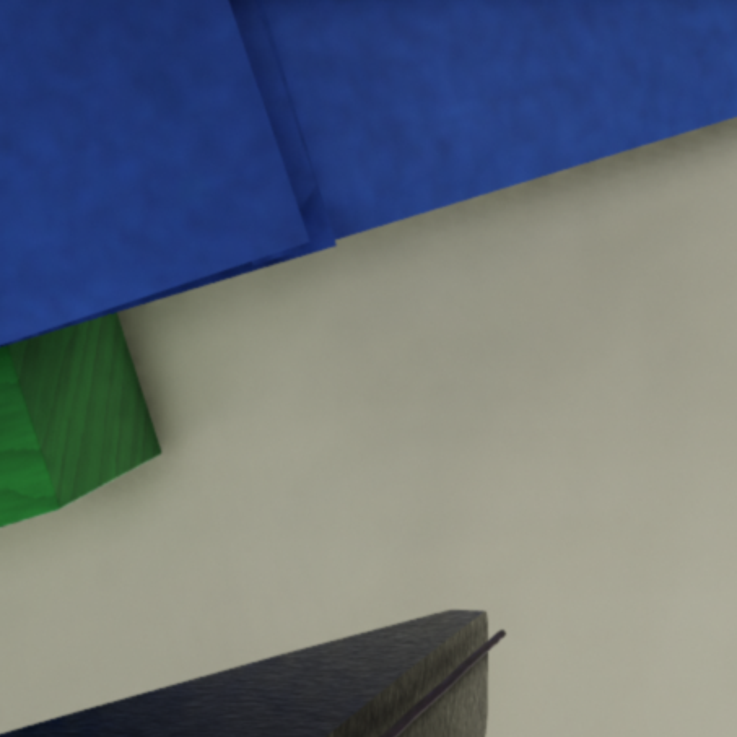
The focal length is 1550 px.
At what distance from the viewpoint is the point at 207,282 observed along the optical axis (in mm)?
166

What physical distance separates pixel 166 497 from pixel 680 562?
0.070 metres

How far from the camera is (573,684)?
0.209m

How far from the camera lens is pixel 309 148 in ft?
0.534

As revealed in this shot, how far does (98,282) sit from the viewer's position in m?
0.164

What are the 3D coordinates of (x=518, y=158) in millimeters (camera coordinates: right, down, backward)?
(17, -24, -173)

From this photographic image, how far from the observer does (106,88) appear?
0.525 ft

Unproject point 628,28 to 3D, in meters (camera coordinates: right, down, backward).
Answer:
(0.030, -0.040, -0.178)

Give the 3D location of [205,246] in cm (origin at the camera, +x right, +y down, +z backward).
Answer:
(-1.6, -1.3, -16.1)

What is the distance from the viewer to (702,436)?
8.00 inches

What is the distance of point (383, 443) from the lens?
21.0cm

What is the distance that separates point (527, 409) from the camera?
0.206 m

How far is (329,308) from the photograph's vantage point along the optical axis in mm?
209
